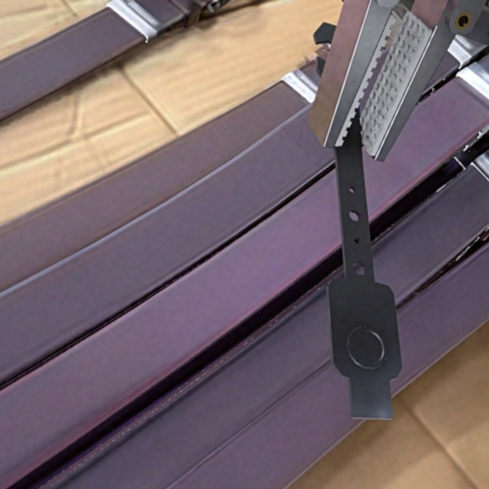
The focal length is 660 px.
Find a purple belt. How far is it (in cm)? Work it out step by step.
Position in the image: (133, 340)
Edges: (115, 320), (158, 381)
Size in pixels = √((158 - 115)² + (381 - 320)²) = 75 px
Physical size ≈ 3.4 cm
Distance = focal length · physical size / size in pixels = 660 · 3.4 / 75 = 29.9 cm
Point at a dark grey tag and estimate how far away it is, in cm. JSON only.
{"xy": [352, 298], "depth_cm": 24.7}
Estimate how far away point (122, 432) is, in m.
0.307
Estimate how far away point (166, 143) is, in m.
0.407
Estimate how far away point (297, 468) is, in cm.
30.8
